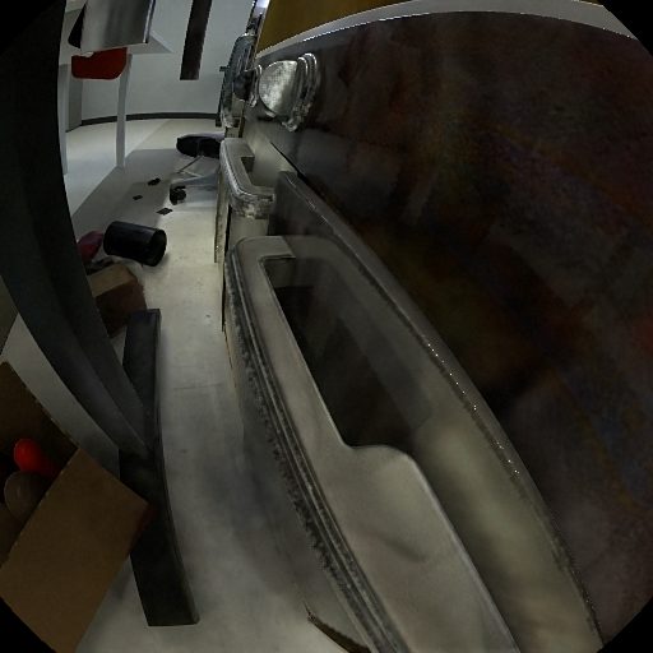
the spot at pixel 315,64 camera range - 11.7cm
the spot at pixel 288,364 camera range - 9.5cm
the knob located at 277,86 camera range - 13.2cm
the spot at pixel 253,583 camera range - 31.0cm
the spot at pixel 629,341 camera range - 3.1cm
the spot at pixel 166,598 camera range - 22.3cm
the spot at pixel 49,163 observed depth - 11.0cm
